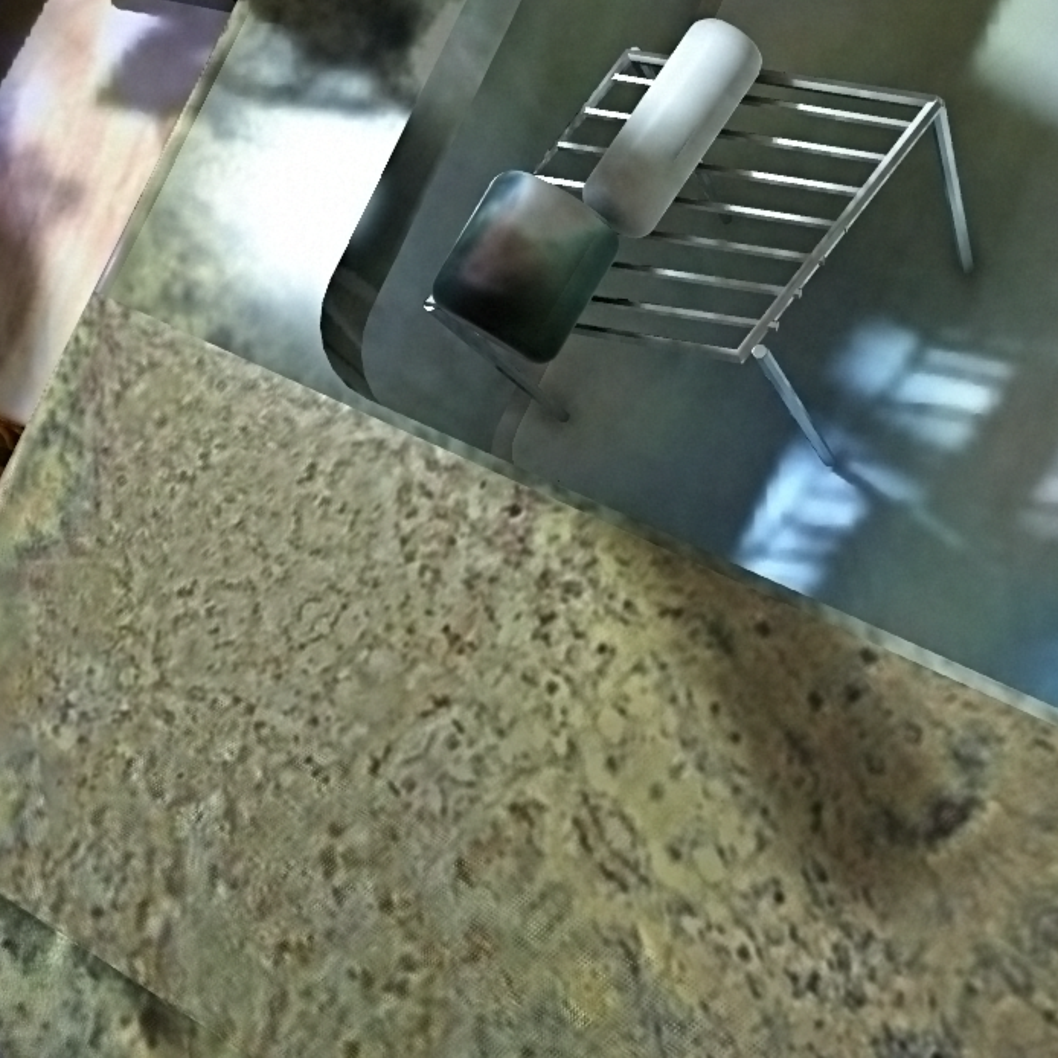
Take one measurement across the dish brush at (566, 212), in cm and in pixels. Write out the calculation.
True size ≈ 14.1 cm
Opposite edges: (475, 332), (715, 18)
Size in pixels = √((715 - 475)² + (332 - 18)²) = 395 px
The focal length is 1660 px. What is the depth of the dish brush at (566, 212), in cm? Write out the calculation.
Depth = focal length × true size / size in pixels = 1660 × 14.1 / 395 = 59.3 cm
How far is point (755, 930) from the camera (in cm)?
51.2
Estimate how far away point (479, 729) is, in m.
0.554
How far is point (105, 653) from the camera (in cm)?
60.7
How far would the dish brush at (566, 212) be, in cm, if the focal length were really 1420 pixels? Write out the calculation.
Depth = focal length × true size / size in pixels = 1420 × 14.1 / 395 = 50.7 cm
